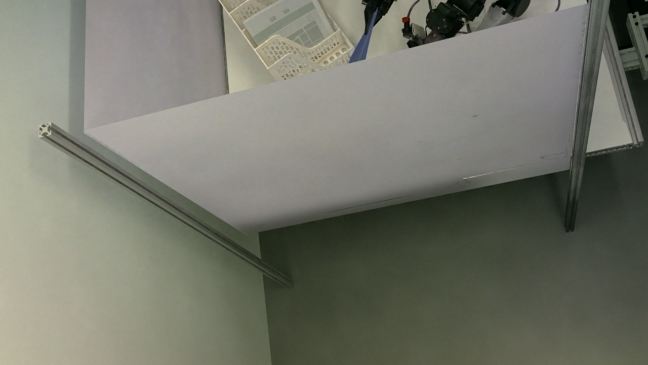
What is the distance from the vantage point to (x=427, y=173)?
2.19 m

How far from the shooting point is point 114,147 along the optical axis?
5.707 ft

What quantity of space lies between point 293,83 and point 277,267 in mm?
1699

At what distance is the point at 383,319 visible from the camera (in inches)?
117.44

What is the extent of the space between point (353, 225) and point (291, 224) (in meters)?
0.68

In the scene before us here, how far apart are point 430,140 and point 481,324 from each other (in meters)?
1.17

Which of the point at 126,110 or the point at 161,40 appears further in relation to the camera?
the point at 161,40

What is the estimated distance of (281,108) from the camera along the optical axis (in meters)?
1.66

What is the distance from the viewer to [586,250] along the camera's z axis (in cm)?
286.4

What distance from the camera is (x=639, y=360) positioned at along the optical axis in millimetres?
2700

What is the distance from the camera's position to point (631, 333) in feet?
8.97

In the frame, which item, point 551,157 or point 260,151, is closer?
point 260,151

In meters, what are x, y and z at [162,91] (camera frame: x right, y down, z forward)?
(-0.439, -0.247, 2.078)

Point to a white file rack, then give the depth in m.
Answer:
[264,58], 2.348 m

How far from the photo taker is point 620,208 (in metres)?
2.88

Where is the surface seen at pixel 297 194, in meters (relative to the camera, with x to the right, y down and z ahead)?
(-0.077, 0.036, 2.220)

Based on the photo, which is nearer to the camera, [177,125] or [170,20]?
[177,125]

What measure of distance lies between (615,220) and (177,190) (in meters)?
1.70
